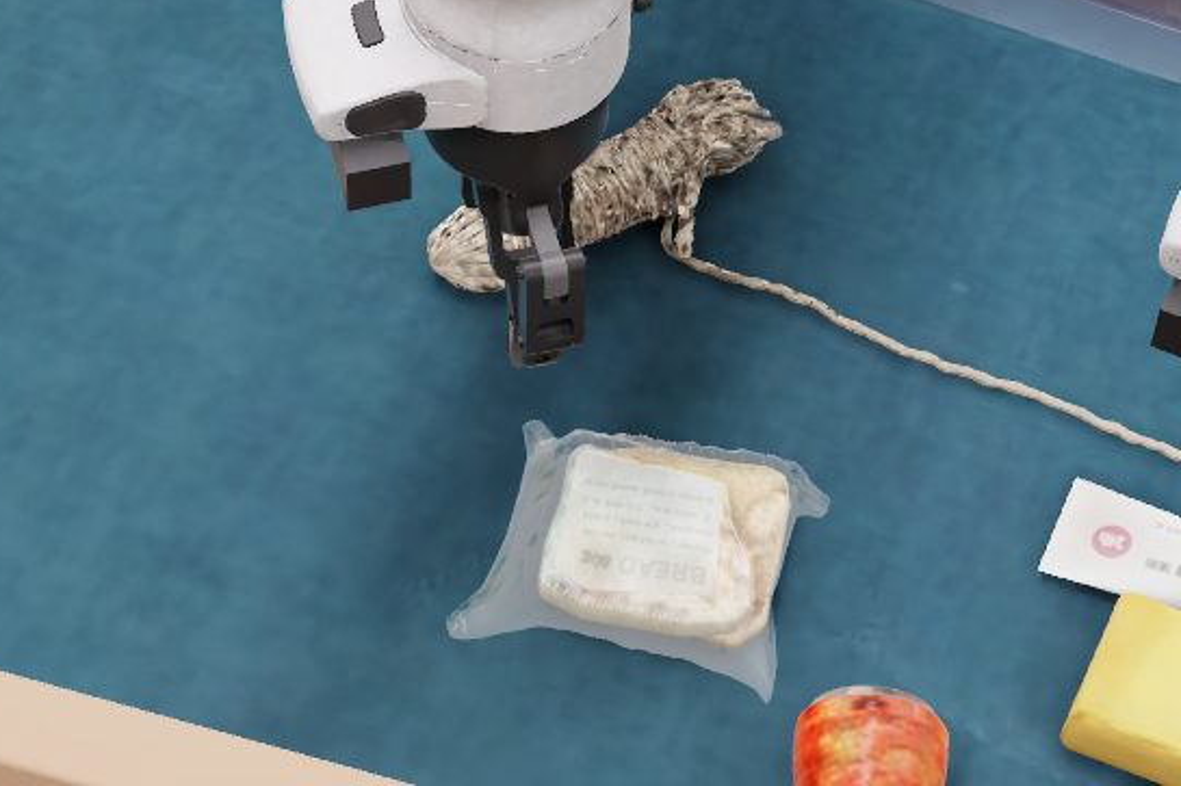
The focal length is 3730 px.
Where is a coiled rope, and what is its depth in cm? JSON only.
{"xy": [627, 180], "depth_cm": 175.8}
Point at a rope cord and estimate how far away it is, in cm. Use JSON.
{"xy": [1171, 453], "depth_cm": 171.4}
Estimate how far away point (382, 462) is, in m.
1.72
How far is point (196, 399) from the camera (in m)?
1.74
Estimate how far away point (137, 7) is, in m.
1.86
